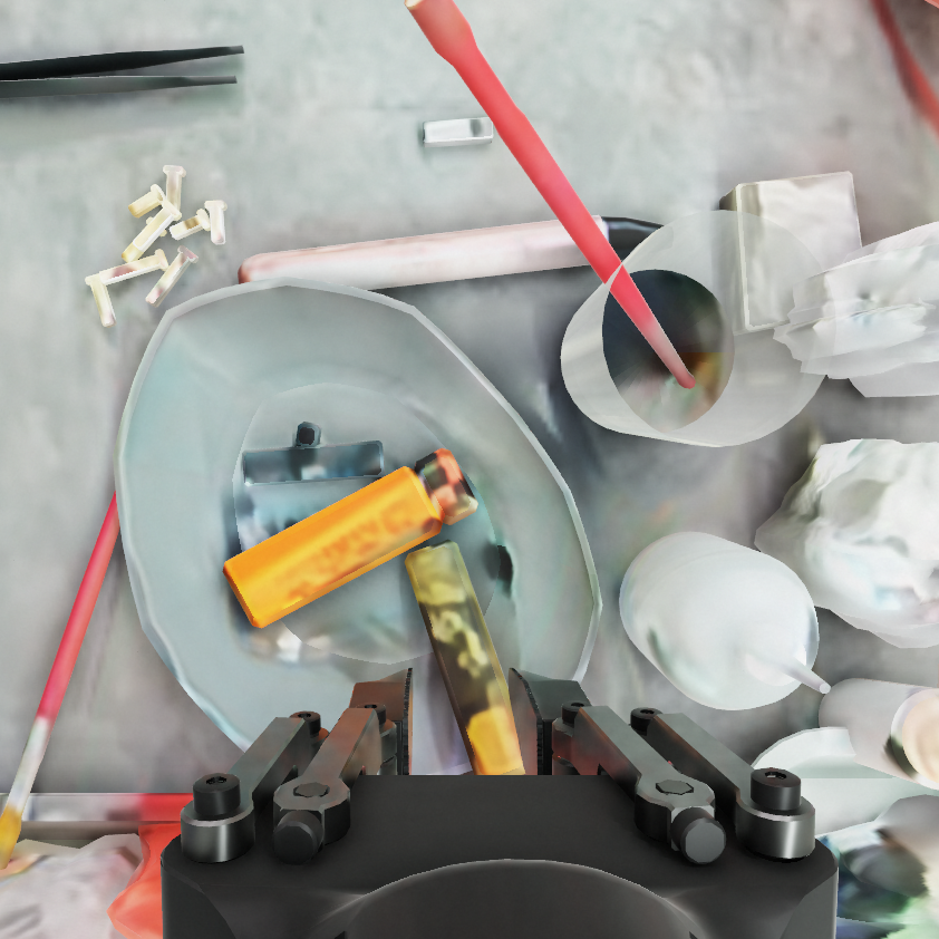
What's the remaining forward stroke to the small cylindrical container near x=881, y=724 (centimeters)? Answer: 0.9 cm
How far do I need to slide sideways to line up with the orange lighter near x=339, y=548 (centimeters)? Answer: Left: 3.7 cm
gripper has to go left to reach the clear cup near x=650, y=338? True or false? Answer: False
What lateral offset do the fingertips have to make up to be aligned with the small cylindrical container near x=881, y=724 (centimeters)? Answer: Right: 12.3 cm
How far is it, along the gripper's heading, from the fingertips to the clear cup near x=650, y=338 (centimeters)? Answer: 1.1 cm
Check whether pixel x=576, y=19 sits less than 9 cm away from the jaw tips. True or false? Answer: False
